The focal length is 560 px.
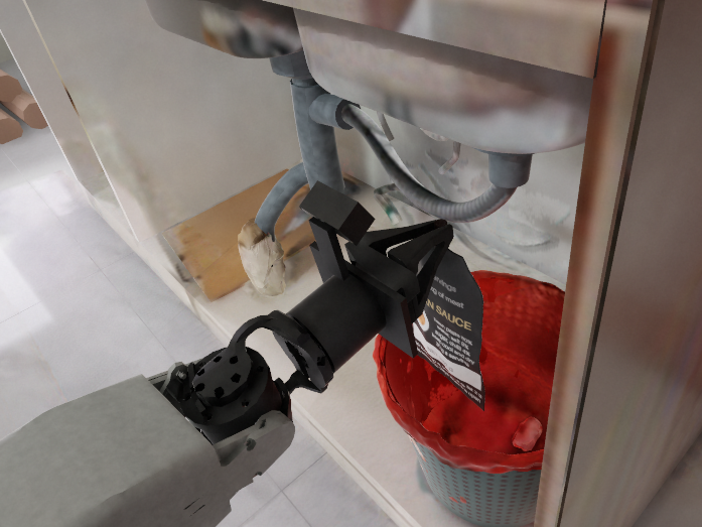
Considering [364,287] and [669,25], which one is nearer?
[669,25]

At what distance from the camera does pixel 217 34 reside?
2.031 ft

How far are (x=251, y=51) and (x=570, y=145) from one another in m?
0.378

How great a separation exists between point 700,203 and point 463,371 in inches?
11.33

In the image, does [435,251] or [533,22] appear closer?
[533,22]

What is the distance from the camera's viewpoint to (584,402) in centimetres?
33.3

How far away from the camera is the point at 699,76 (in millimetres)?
233

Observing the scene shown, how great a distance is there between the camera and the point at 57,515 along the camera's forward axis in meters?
0.278

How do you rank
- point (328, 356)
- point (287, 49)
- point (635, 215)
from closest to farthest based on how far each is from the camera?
point (635, 215)
point (328, 356)
point (287, 49)

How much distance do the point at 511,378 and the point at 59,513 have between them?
2.154 feet

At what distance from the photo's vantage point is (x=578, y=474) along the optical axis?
40.4 centimetres

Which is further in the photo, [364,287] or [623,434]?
[623,434]

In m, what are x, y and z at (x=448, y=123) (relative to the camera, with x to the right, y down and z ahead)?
(0.071, -0.102, 0.401)

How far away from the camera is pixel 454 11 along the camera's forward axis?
0.248m

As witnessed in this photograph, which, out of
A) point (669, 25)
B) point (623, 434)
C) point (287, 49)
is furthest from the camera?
point (287, 49)

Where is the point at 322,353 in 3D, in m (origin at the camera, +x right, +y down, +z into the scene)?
(-0.019, 0.062, 0.388)

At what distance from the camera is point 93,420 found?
32.9 cm

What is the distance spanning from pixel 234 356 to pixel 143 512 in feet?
0.349

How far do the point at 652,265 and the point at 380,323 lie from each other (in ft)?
0.620

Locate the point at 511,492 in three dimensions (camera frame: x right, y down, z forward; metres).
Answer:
(0.175, 0.249, 0.607)

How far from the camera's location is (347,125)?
79.9 cm

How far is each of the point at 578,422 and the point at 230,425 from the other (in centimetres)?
21.9

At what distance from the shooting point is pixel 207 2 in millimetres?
594
